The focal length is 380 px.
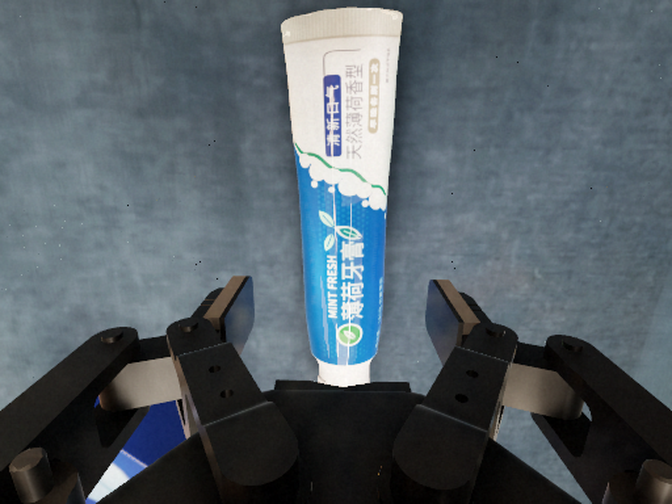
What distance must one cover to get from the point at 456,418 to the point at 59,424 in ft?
0.250

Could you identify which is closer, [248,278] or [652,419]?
[652,419]

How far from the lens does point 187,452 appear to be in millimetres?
67

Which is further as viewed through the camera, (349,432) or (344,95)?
(344,95)

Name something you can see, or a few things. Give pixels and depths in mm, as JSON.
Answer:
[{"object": "toothpaste tube", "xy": [343, 336], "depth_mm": 185}]

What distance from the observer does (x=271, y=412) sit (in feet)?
0.212

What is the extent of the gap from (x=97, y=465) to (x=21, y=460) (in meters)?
0.026

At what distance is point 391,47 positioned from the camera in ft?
0.563

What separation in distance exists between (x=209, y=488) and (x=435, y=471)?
36mm

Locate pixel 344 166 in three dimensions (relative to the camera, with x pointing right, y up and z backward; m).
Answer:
(0.004, 0.039, -0.172)

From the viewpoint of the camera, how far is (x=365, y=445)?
2.71 inches

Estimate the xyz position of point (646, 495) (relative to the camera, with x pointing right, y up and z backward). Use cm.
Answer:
(5.3, -4.2, -6.4)

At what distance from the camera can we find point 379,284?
0.189 metres

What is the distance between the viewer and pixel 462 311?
0.393 ft

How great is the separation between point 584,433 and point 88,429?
0.391ft

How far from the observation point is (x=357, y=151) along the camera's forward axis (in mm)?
171

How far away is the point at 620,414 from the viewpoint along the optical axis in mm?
76

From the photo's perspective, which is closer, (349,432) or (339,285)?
(349,432)
